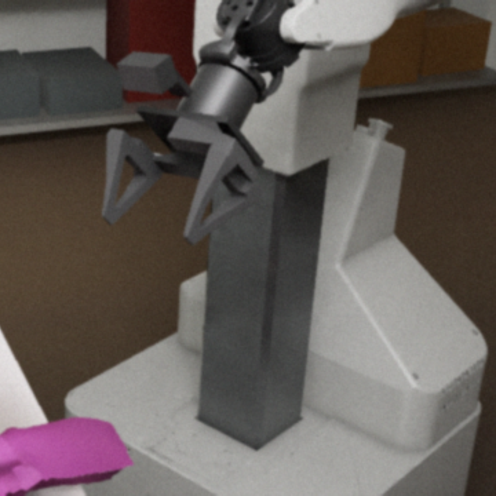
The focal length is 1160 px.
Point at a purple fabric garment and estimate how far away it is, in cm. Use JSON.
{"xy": [79, 449], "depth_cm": 86.3}
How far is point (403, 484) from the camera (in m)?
1.684
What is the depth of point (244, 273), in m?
1.636
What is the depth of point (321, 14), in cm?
101.6
